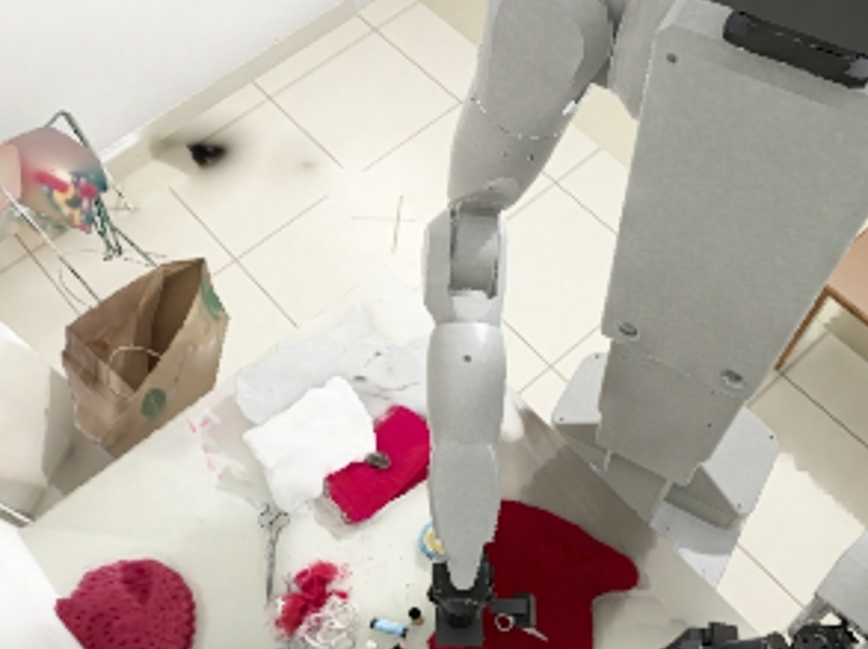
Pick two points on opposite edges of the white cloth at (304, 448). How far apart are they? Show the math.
Actual span ≈ 19.2 cm
Endpoints: (266, 474), (364, 411)
Apparent span = sqrt((364 - 266)^2 + (474 - 411)^2) = 117 px
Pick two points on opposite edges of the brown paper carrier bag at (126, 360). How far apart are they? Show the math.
Actual span ≈ 27.7 cm
Endpoints: (62, 367), (221, 352)
Apparent span = sqrt((221 - 62)^2 + (367 - 352)^2) = 160 px
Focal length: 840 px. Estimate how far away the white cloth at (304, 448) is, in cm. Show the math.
Depth = focal length * actual span / apparent span = 840 * 19.2 / 117 = 137.8 cm
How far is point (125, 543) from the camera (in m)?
1.388
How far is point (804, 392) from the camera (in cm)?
227.7
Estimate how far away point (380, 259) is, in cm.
250.0
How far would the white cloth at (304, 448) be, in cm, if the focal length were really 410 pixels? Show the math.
Depth = focal length * actual span / apparent span = 410 * 19.2 / 117 = 67.3 cm
